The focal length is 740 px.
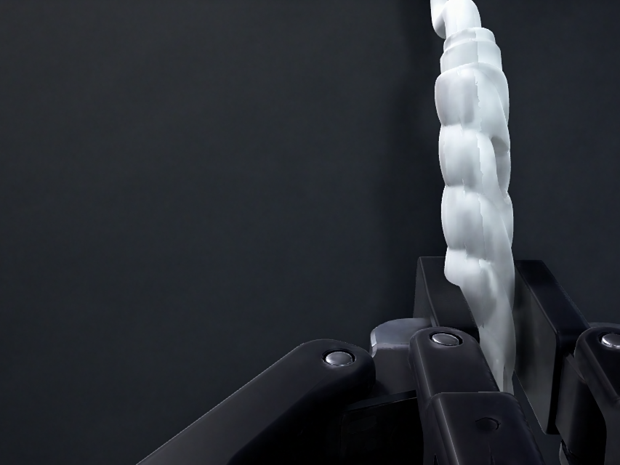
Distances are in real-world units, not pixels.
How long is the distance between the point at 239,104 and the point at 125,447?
99 mm

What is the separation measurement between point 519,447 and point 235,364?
0.105 meters

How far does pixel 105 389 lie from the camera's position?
0.598 ft

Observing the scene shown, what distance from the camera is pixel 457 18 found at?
0.172 meters

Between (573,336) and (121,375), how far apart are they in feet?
0.356

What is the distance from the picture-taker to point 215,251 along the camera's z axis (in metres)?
0.197

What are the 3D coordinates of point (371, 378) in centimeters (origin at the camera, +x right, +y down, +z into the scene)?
(1.0, 2.3, 11.6)

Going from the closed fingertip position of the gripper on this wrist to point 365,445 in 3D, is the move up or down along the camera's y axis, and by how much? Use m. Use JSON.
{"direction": "down", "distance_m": 0.019}

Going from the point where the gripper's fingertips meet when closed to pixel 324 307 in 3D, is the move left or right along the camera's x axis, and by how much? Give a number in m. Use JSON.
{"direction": "left", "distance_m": 0.034}

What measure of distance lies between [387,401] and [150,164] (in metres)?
0.116

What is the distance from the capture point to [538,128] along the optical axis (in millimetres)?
210

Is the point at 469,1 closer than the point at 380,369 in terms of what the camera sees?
No

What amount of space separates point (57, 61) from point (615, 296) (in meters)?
0.171

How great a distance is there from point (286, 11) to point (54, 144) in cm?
8.0

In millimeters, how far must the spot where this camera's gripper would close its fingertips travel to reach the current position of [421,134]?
59

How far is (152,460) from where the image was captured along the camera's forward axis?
0.310 ft

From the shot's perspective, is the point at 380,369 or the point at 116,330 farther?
the point at 116,330

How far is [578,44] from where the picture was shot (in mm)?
222

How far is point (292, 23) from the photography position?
22.6cm

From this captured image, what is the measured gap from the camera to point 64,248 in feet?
0.648

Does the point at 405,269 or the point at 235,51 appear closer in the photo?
the point at 405,269

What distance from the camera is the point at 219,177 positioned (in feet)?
0.674

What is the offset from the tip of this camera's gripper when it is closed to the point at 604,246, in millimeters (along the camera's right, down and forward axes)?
(41, -11, 26)

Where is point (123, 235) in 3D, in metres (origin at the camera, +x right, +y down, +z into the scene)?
(-0.050, 0.001, 0.199)

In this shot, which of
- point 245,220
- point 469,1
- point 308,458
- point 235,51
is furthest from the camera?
point 235,51

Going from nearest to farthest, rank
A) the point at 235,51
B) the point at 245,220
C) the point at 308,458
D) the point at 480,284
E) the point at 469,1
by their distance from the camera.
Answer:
the point at 308,458, the point at 480,284, the point at 469,1, the point at 245,220, the point at 235,51

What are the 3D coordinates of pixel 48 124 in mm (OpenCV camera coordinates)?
(-75, -31, 213)
